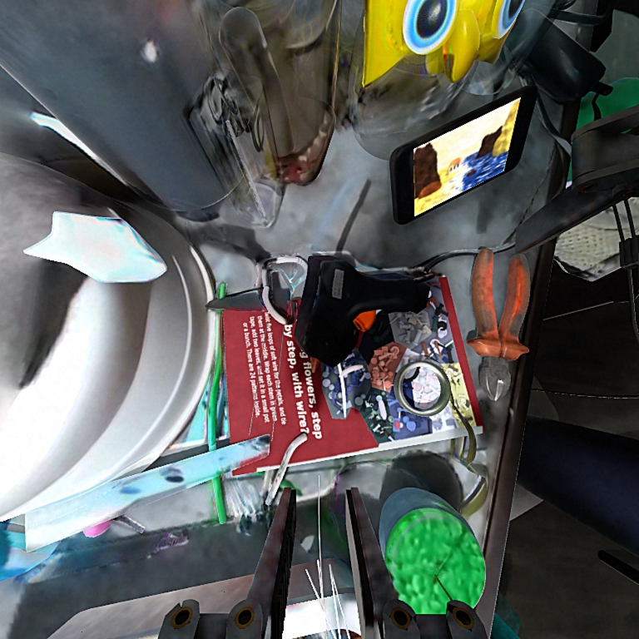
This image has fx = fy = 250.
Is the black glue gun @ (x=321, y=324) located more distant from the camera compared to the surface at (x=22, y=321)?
Yes.
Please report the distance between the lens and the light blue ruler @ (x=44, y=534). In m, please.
About 0.212 metres.
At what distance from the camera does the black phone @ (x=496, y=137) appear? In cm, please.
About 25.7 centimetres.
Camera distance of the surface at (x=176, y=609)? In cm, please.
About 7.9 centimetres.
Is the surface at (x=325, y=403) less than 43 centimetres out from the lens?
Yes.
